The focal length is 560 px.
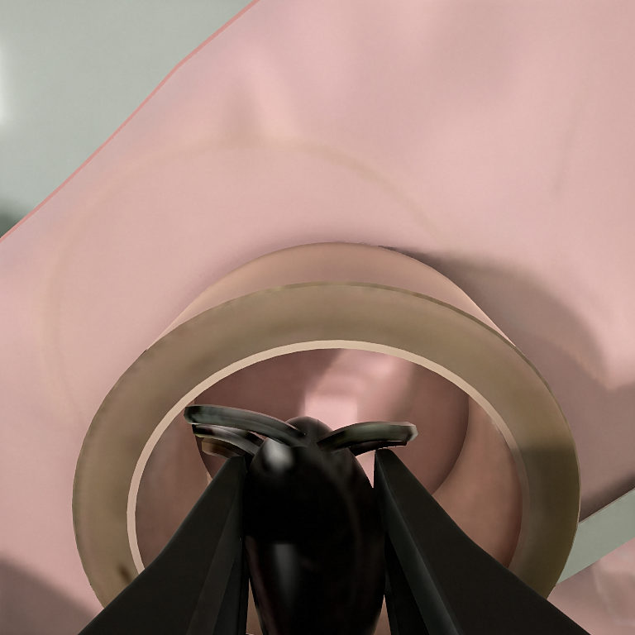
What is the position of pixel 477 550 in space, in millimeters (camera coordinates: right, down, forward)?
(20, 30, 72)

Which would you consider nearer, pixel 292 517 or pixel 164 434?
pixel 292 517

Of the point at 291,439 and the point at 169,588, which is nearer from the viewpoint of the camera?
the point at 169,588

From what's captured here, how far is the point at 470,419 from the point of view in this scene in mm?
154

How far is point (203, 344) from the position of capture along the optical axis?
0.097 metres

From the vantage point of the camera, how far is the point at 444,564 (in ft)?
0.228

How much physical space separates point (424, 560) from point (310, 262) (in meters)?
0.061

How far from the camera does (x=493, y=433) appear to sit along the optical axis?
0.126m

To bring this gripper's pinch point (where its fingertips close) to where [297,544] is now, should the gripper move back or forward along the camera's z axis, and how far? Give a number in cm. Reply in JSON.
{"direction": "back", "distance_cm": 1.8}

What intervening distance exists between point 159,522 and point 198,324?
0.052 metres

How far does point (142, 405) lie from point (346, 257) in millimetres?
50

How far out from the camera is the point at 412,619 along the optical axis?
92 mm

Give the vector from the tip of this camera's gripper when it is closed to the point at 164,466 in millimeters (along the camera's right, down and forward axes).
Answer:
(-33, 2, 14)

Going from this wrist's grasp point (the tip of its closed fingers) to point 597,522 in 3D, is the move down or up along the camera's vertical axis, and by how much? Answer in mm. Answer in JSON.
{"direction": "down", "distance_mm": 28}

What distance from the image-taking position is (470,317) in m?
0.098

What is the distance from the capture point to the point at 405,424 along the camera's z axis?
105 mm

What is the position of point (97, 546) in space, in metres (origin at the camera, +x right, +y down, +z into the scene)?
(-0.042, 0.044, 0.109)

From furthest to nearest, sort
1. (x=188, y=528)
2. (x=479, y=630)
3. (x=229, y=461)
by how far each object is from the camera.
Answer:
(x=229, y=461), (x=188, y=528), (x=479, y=630)

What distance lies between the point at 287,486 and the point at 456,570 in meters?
0.035

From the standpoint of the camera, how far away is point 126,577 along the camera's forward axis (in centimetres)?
11.2

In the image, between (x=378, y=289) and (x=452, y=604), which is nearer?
(x=452, y=604)

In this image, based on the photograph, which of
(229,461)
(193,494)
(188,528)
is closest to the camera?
(188,528)

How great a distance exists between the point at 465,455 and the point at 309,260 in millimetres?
76

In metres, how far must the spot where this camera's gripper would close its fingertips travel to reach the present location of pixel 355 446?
0.012

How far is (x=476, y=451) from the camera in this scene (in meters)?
0.146

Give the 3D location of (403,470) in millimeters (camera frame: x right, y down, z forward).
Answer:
(15, 26, 97)
